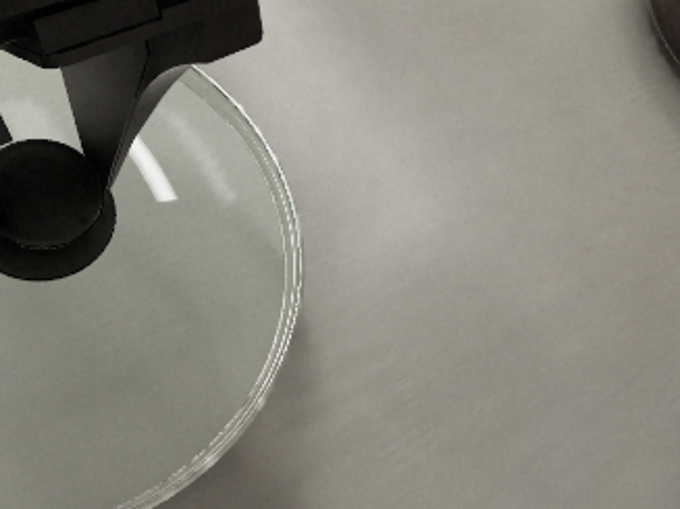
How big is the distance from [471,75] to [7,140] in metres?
0.442

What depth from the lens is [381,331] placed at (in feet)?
1.321

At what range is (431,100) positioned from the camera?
49.8cm

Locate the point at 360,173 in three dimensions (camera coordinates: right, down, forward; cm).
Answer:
(1.3, -5.6, 44.7)

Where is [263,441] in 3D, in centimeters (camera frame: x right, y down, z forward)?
(-4.1, 9.8, 35.2)

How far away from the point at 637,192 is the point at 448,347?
23.0cm

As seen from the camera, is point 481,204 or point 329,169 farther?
point 481,204

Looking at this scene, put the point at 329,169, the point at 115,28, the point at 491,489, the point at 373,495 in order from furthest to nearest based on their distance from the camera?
the point at 329,169
the point at 491,489
the point at 373,495
the point at 115,28

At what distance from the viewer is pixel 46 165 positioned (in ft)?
0.788

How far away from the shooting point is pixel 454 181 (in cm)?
47.2

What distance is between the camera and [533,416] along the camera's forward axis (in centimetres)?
41.4

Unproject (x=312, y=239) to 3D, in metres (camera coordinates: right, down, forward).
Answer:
(-0.018, -0.010, 0.412)

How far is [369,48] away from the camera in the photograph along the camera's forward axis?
1.637 ft

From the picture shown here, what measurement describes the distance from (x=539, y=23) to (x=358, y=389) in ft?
1.255

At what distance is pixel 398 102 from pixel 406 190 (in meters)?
0.075

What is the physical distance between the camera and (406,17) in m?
0.528

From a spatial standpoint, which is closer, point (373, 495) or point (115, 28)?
point (115, 28)

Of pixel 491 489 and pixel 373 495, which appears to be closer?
pixel 373 495

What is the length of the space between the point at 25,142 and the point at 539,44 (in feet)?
1.506

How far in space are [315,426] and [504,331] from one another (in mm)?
144

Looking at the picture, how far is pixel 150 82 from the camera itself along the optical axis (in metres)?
0.191

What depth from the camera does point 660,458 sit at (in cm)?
43.3

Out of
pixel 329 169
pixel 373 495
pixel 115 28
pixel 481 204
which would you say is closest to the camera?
pixel 115 28
